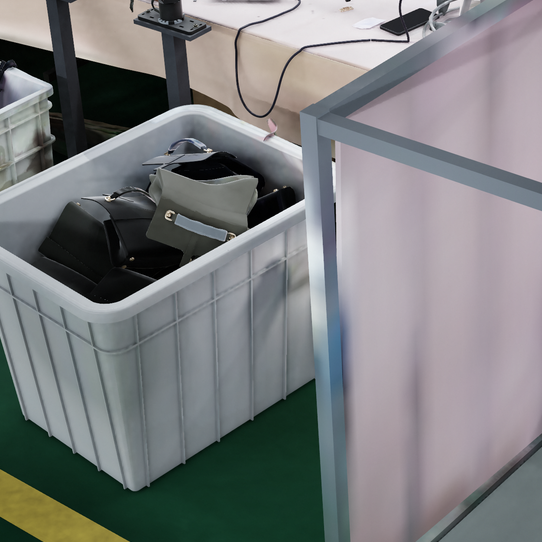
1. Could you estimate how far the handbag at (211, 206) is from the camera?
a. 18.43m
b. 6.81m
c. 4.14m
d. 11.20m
c
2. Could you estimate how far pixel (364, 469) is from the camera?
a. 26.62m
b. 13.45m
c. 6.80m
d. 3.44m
d
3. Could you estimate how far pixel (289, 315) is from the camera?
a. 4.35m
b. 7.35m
a
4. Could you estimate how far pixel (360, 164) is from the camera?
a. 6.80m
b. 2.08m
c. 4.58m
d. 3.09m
d
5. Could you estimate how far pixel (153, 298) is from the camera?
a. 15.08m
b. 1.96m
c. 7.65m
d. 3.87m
d
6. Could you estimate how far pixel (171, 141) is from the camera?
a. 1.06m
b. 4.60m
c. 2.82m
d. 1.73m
b
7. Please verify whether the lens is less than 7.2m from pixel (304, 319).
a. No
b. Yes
b
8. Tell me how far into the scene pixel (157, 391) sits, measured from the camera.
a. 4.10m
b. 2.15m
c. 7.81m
a
